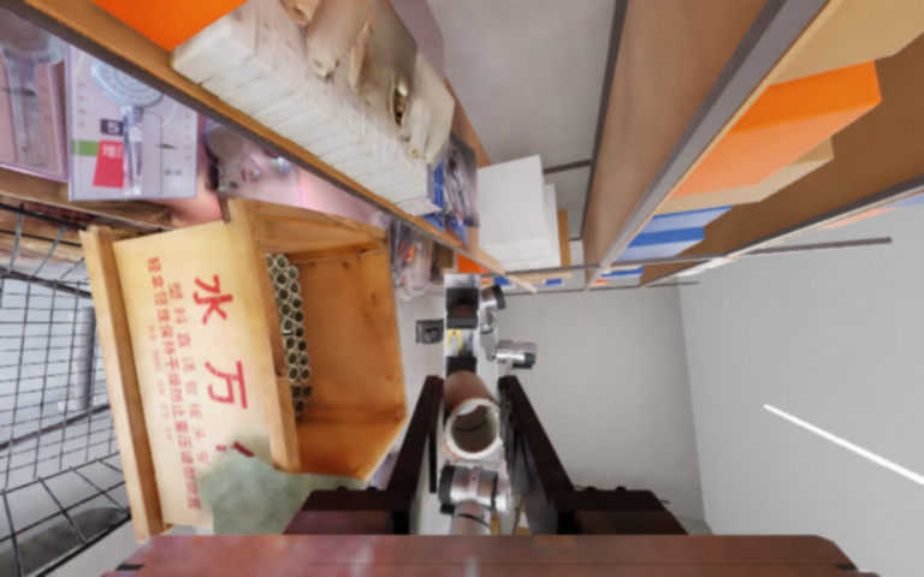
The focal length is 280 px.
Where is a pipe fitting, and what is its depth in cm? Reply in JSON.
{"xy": [472, 434], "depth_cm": 15.5}
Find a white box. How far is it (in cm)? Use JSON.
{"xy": [231, 78], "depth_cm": 23.9}
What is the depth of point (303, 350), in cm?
61.6
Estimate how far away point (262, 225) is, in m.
0.314
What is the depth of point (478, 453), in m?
0.141
